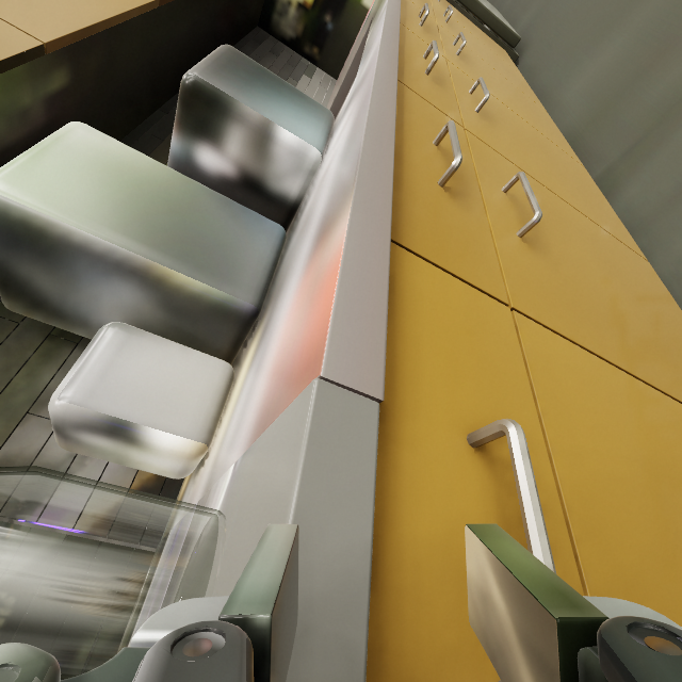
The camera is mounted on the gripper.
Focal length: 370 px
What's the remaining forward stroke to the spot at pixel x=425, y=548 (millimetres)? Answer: 103 mm more.
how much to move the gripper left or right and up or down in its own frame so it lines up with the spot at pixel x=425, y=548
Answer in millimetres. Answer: It's 32 mm right and 37 mm down.
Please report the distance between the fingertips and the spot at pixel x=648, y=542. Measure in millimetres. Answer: Estimated at 305 mm.
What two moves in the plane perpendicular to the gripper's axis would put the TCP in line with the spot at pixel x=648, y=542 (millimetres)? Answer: Move 219 mm right and 72 mm down.
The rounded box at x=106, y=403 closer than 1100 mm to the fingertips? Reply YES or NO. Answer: YES
